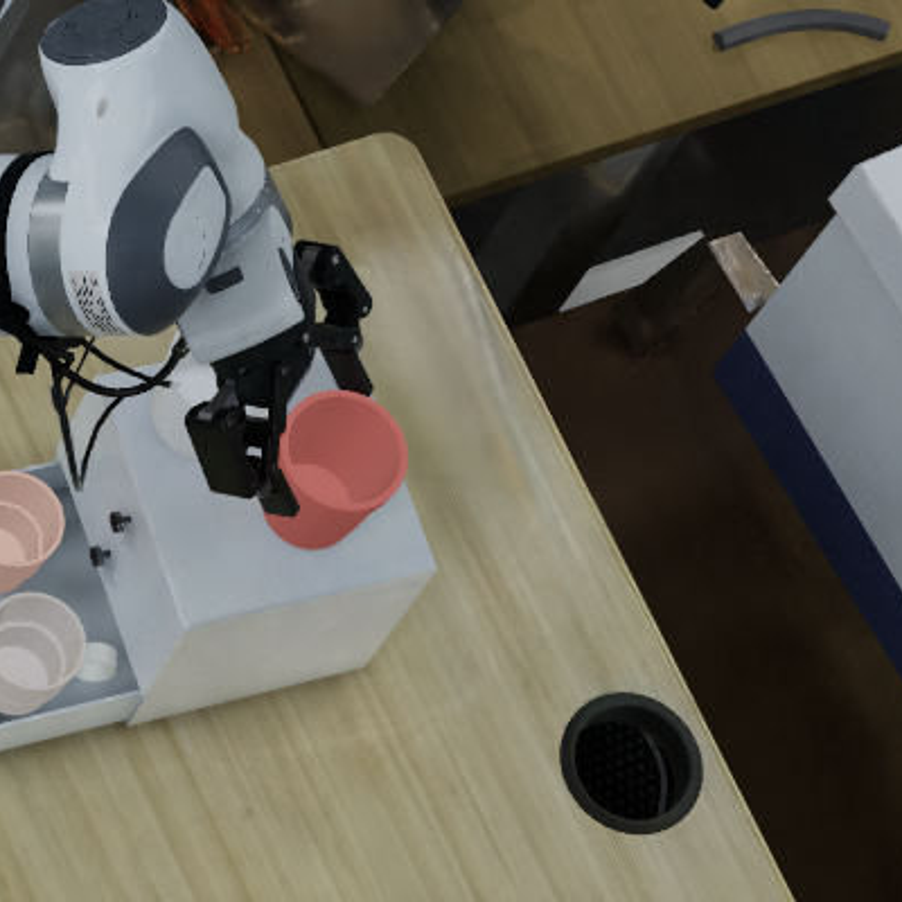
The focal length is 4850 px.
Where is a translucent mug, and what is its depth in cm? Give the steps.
Position in the image: (30, 657)
Endpoints: (14, 595), (56, 694)
Size in pixels = √((56 - 14)² + (694 - 595)²) = 108 px
True size ≈ 6.4 cm
Depth = focal length · true size / size in pixels = 4850 · 6.4 / 108 = 287.4 cm
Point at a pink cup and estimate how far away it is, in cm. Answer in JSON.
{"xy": [19, 517], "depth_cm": 293.5}
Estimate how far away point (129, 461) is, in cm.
282.3
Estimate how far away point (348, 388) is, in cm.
280.0
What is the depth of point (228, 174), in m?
2.588
